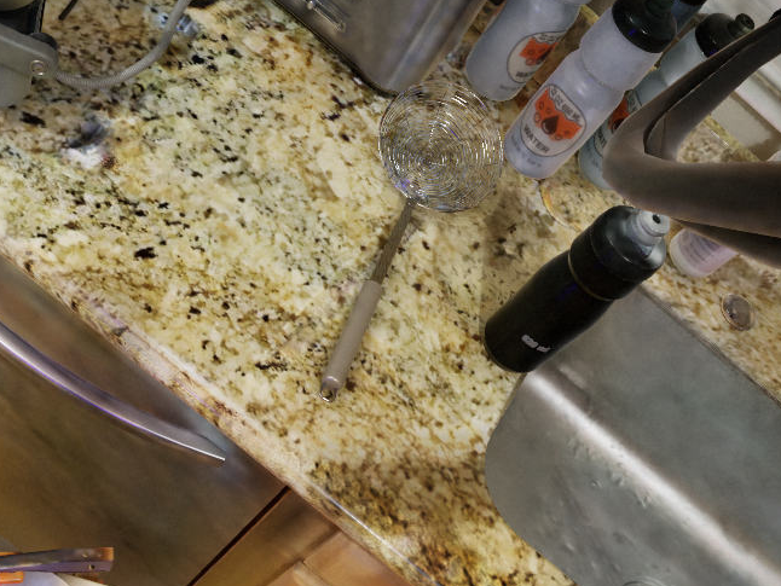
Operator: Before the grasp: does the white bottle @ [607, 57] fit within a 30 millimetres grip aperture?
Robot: No.
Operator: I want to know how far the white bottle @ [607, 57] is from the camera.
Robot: Roughly 878 millimetres.
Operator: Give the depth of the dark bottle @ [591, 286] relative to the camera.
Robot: Roughly 767 millimetres.
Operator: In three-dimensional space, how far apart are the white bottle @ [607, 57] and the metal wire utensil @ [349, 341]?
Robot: Roughly 381 millimetres.
